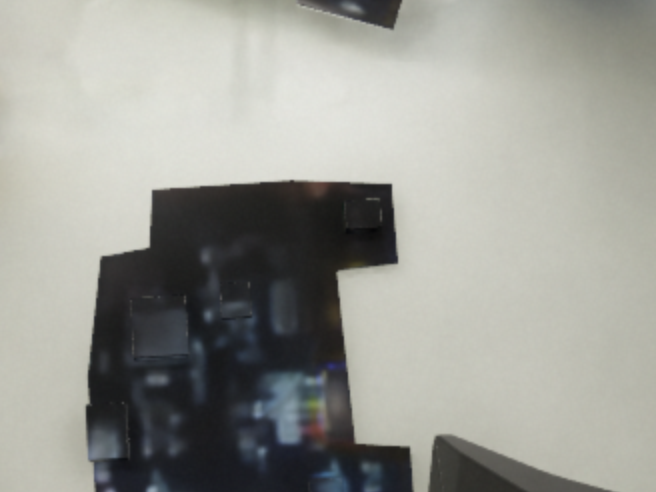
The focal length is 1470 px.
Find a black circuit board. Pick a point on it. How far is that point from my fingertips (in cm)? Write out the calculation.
Where the fingertips would meet: at (202, 475), depth ≈ 20.7 cm
Black circuit board: at (261, 335), depth ≈ 23.9 cm
Ahead = object depth - fingertip depth = 23.9 - 20.7 = 3.2 cm
Right of the fingertips ≈ 1.1 cm
Down from the fingertips ≈ -2.0 cm
Total distance = sqrt(ahead^2 + right^2 + down^2) = sqrt(3.2^2 + 1.1^2 + (-2.0)^2) = 3.9 cm
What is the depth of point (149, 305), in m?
0.238
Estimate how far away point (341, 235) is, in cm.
24.2
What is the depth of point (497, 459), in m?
0.182
